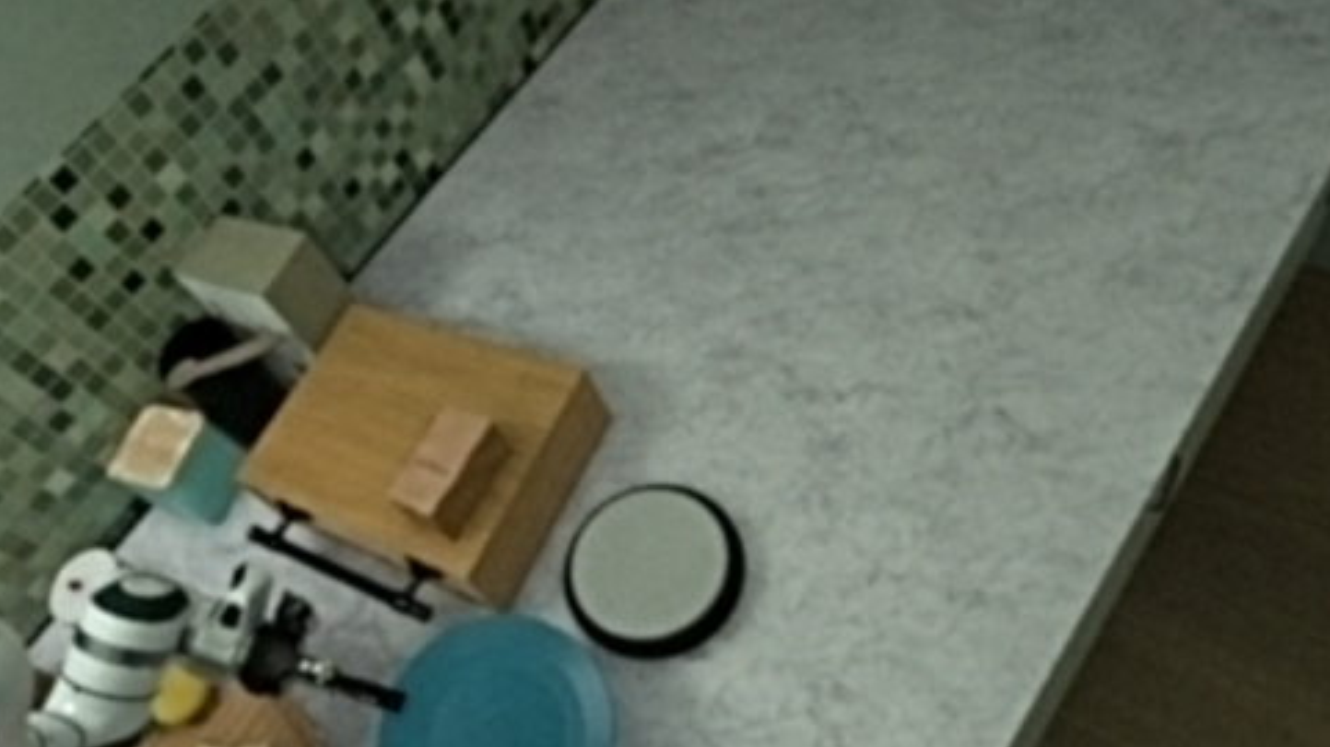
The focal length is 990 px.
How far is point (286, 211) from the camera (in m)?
1.52
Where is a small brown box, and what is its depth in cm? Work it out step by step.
Location: (443, 496)
Endpoints: (417, 525), (483, 417)
Apparent size = sqrt((483 - 417)^2 + (525 - 417)^2) = 127 px
Physical size ≈ 14.7 cm
Distance = focal length * physical size / apparent size = 990 * 14.7 / 127 = 114.6 cm
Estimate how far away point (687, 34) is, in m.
1.71
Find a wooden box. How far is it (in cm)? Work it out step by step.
Location: (294, 466)
Endpoints: (353, 588), (478, 338)
Apparent size = sqrt((478 - 353)^2 + (588 - 338)^2) = 280 px
Physical size ≈ 36.3 cm
Distance = focal length * physical size / apparent size = 990 * 36.3 / 280 = 128.3 cm
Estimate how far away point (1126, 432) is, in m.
1.11
